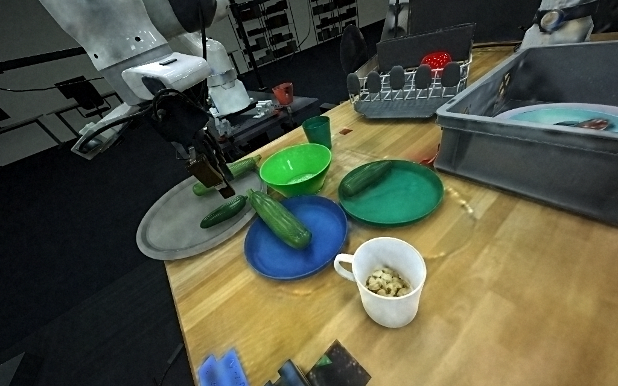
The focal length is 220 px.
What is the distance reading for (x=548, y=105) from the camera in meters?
0.49

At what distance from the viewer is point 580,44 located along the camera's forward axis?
461 mm

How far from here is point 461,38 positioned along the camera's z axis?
71.5cm

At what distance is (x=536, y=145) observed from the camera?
0.31 metres

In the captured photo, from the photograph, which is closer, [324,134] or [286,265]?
[286,265]

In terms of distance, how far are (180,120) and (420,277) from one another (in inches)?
13.95

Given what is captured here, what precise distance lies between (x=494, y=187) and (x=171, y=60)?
512mm

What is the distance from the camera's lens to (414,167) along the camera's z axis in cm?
45.3

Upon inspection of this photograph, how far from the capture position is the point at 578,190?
30.0 cm

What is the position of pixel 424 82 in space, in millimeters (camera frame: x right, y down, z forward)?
(290, -278, 563)

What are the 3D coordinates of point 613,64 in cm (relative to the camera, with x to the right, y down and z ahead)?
(60.3, -25.4, 44.3)

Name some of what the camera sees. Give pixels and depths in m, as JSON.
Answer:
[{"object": "white mug", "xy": [385, 256], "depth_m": 0.276}, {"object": "green vegetable", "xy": [218, 213], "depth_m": 0.466}, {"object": "zucchini", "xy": [297, 238], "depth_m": 0.348}, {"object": "green bowl", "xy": [280, 169], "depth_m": 0.537}]

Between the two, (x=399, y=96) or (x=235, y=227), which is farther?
(x=399, y=96)

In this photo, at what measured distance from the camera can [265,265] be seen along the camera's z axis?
369 mm

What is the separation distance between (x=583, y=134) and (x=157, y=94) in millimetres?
478

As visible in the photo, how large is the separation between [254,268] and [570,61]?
773 mm

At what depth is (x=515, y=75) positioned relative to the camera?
0.55 metres

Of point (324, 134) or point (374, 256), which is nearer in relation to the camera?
point (374, 256)
